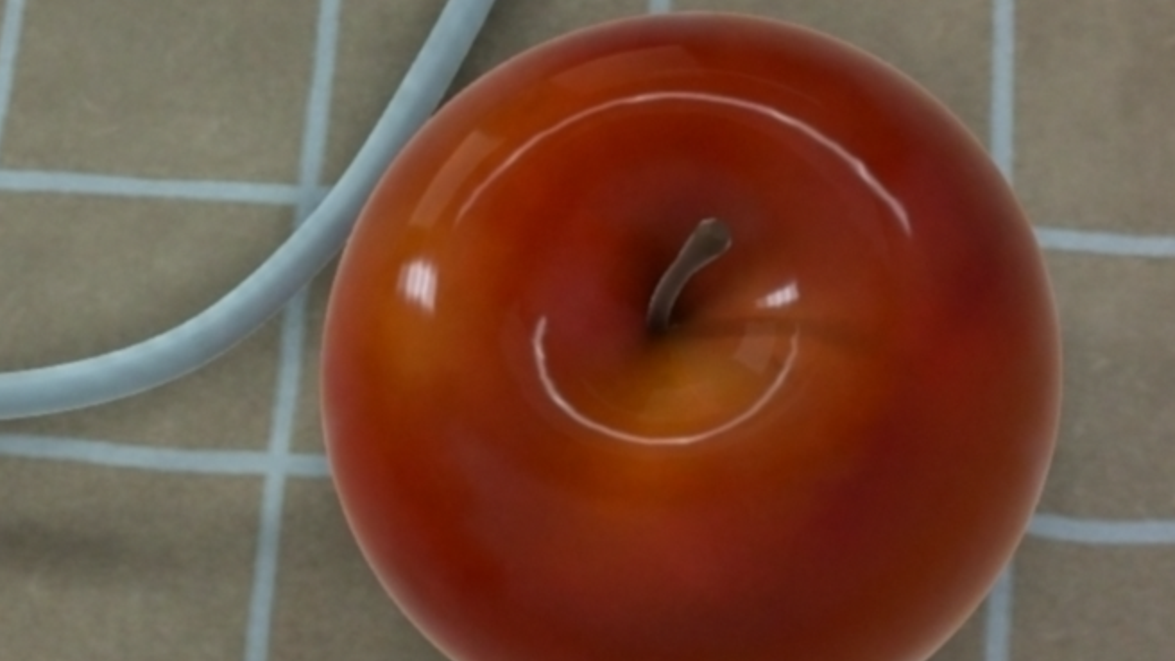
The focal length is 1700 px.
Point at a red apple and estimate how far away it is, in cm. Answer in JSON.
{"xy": [595, 468], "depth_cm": 15.8}
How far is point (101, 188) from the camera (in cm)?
24.6
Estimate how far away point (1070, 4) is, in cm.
23.8
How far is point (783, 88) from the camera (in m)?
0.17
